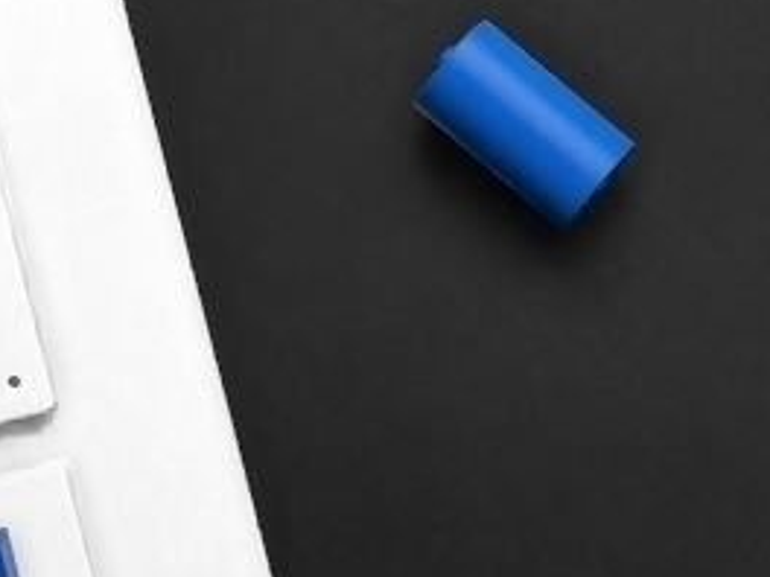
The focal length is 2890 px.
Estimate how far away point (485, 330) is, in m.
0.866
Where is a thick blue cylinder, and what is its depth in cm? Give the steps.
Location: (523, 94)
Edge pixels: (441, 55), (601, 189)
Apparent span = √((601 - 441)² + (189 - 55)²) = 209 px
Physical span ≈ 6.0 cm
Distance = focal length · physical span / apparent span = 2890 · 6.0 / 209 = 83.0 cm
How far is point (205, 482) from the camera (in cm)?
86.0
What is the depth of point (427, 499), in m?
0.865
